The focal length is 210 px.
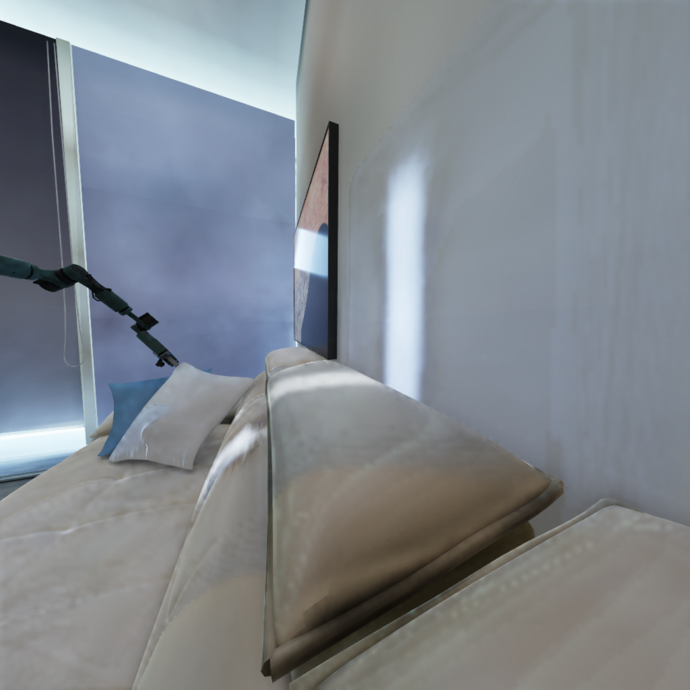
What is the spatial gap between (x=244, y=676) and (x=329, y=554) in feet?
0.356

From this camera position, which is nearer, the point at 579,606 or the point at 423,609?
the point at 579,606

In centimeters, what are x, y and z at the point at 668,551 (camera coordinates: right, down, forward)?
(14.2, 9.1, 9.4)

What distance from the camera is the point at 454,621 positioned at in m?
0.089

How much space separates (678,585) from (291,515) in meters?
0.181

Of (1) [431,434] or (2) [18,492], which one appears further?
(2) [18,492]

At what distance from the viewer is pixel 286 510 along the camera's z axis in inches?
6.28

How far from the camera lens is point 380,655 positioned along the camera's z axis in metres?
0.088

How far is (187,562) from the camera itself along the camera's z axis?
0.285 meters

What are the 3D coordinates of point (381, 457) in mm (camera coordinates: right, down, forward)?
(30, 93, 177)

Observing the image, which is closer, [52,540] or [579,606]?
[579,606]

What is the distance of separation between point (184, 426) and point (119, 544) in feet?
1.108

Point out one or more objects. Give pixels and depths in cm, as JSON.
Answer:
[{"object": "white cushion", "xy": [202, 408], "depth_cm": 83.6}]

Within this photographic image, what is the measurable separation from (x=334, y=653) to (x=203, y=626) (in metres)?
0.137

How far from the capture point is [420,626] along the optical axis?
9.3cm

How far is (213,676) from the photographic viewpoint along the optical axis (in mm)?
143

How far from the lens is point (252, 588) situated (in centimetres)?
18.4

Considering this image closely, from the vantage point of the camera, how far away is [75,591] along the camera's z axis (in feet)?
1.347
